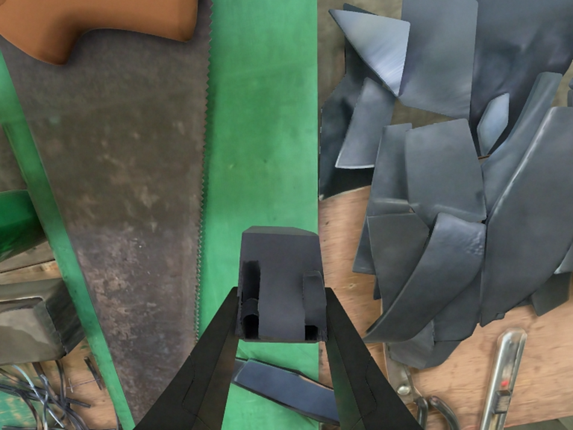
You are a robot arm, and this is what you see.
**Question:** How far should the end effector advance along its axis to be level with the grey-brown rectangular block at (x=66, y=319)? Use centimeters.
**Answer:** 3.8

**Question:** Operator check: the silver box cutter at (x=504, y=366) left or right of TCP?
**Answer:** right

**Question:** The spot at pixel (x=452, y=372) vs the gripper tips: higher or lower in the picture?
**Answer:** lower

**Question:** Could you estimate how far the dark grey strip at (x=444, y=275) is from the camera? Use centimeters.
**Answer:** 15.9

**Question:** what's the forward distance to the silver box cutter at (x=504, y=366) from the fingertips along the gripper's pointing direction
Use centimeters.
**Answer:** 2.6

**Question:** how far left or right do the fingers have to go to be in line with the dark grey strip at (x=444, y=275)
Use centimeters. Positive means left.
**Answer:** -10.7

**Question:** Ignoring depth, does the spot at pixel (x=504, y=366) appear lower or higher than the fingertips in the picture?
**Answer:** lower

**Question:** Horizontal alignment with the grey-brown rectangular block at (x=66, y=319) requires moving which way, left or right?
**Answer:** left

